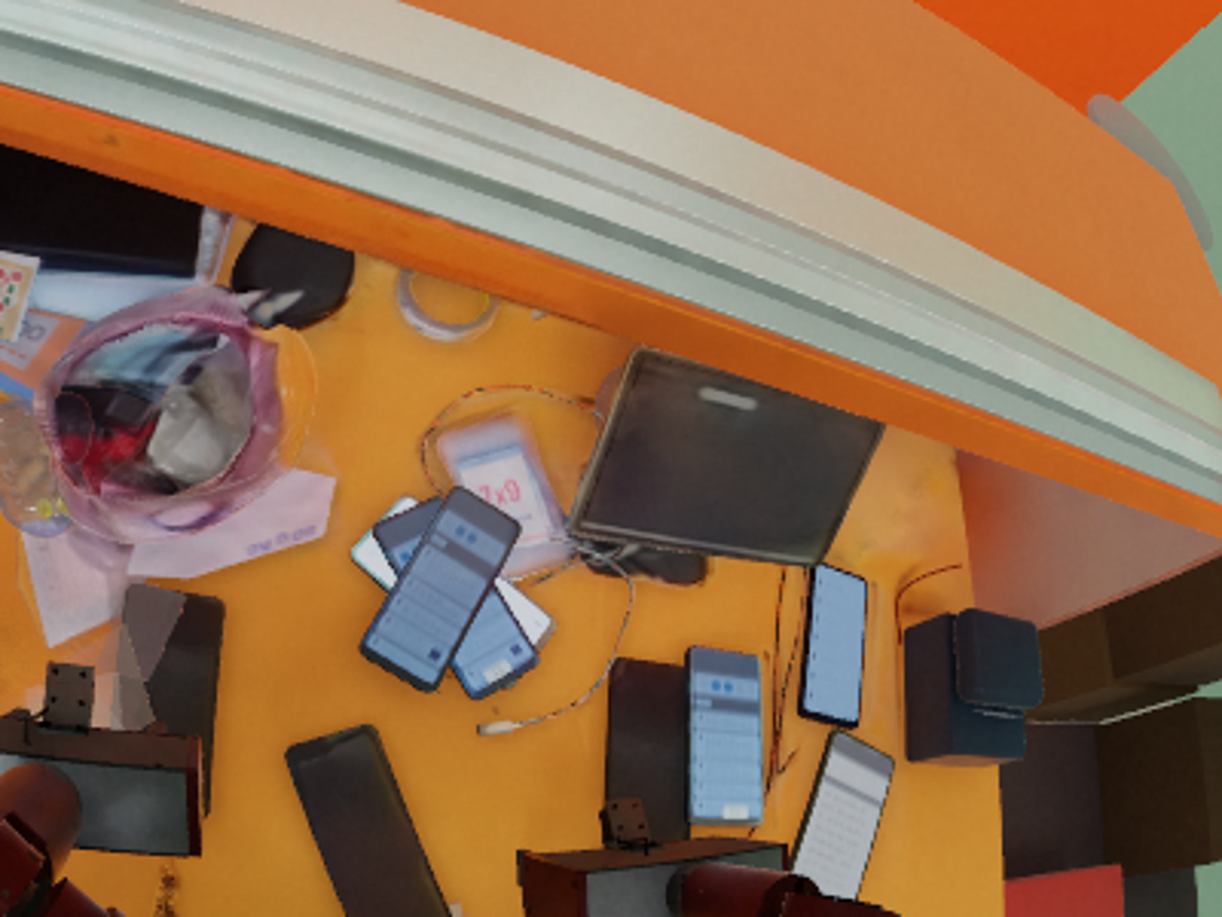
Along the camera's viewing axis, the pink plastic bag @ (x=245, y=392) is 60 cm out.
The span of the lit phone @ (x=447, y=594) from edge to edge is 7 cm.
